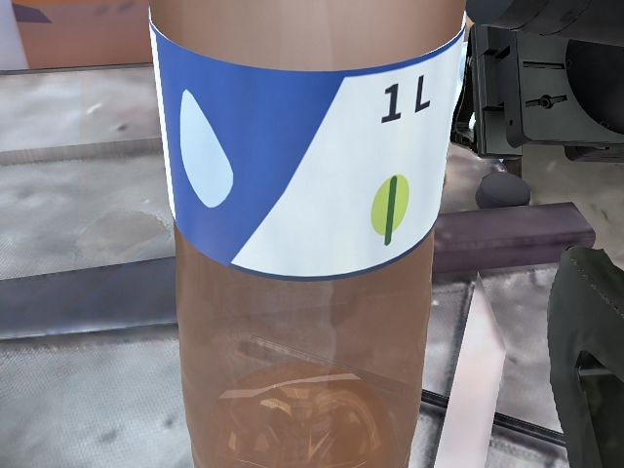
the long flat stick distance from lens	304 mm
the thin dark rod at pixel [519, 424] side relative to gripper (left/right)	right
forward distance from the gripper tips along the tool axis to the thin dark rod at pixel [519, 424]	91 mm
